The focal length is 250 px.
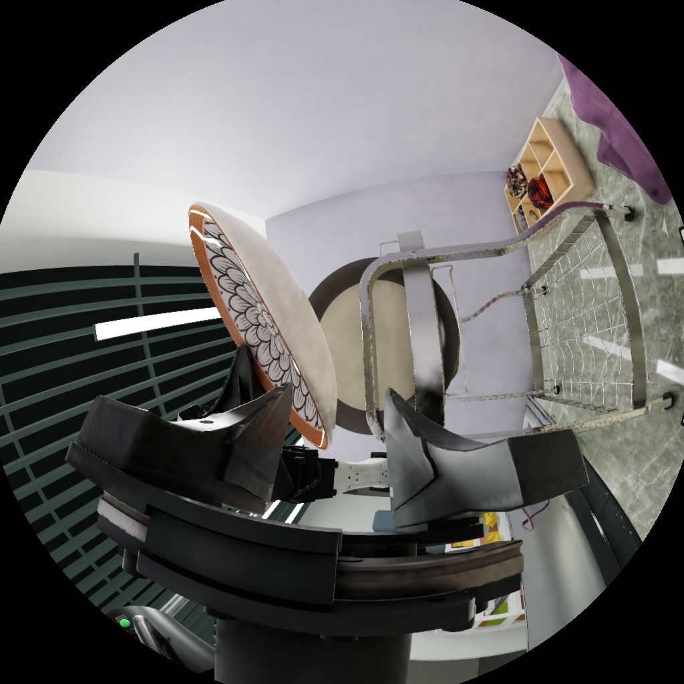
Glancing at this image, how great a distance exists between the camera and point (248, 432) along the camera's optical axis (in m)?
0.08

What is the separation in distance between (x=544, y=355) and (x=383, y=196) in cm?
68.8

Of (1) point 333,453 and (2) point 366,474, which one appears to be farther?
(1) point 333,453

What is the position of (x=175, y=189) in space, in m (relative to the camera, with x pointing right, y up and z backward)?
(-0.414, 0.380, -0.440)

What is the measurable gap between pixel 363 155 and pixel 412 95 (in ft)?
0.78

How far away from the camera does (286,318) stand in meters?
0.09

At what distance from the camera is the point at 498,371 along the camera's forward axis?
2.284 ft

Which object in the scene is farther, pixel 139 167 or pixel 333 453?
pixel 333 453

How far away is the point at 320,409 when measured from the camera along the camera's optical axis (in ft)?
0.35

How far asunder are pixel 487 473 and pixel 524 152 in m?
0.63

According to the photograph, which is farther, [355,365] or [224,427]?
[355,365]

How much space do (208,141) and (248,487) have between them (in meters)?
0.55

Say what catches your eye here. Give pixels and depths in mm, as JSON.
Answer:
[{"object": "silver dish rack", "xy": [434, 409], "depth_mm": 234}, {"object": "dark patterned rolled cloth", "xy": [518, 174], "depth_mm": 364}, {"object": "patterned plate", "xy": [226, 256], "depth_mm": 196}]

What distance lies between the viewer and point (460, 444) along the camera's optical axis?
0.07 m

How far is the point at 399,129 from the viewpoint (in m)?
0.40

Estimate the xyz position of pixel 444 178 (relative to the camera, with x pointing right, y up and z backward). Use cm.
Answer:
(32.9, 52.6, -63.1)

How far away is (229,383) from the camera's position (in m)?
0.27

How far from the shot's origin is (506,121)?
1.033 ft
